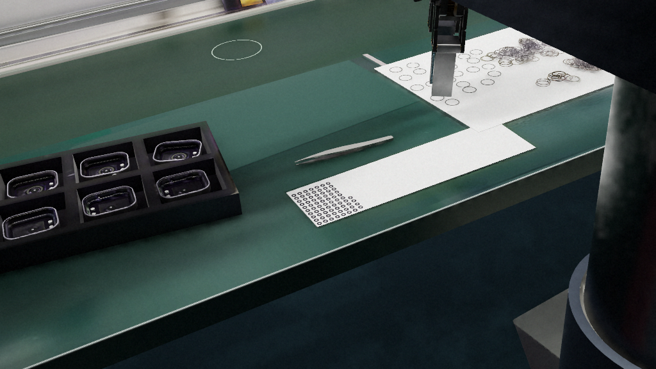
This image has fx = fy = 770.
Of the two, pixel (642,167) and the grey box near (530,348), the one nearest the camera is pixel (642,167).
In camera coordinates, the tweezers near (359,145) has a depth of 34 in.
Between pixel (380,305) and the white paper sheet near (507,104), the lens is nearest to the white paper sheet near (507,104).
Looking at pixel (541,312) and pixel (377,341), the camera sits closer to pixel (541,312).
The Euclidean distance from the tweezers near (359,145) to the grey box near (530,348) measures 18 in.
